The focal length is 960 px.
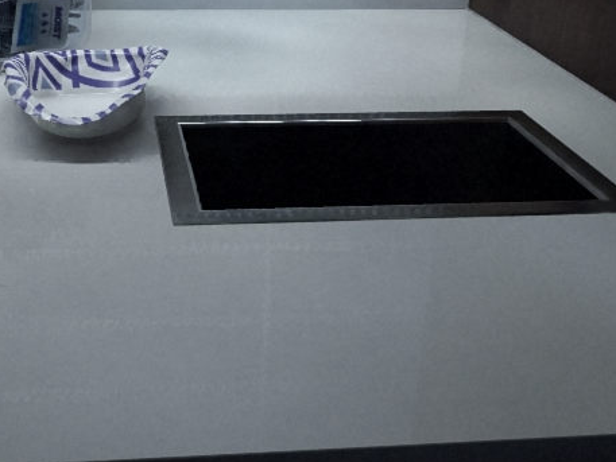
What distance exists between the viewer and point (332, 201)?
0.76m

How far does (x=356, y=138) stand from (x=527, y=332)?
295 millimetres

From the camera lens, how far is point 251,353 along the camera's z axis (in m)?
0.44

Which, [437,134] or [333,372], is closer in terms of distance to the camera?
[333,372]

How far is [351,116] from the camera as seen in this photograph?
737 millimetres

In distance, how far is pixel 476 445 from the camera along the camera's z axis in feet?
1.30

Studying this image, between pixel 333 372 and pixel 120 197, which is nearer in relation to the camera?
pixel 333 372

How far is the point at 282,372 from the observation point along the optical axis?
0.43 metres

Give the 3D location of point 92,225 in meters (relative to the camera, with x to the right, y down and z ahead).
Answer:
(-0.124, -0.003, 0.543)

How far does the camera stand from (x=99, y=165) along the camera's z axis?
0.62 m

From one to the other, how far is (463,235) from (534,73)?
0.36 m

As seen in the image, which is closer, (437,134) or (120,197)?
(120,197)

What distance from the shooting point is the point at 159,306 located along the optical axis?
1.539 feet

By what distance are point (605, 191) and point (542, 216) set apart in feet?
0.20

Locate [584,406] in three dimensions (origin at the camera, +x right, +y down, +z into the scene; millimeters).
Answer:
(114, 72, 425)

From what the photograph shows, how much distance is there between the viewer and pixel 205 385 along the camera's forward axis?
414 millimetres

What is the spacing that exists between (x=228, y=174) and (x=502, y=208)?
8.64 inches

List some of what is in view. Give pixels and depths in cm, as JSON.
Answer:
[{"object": "patterned paper bowl", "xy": [54, 82], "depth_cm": 74.2}]
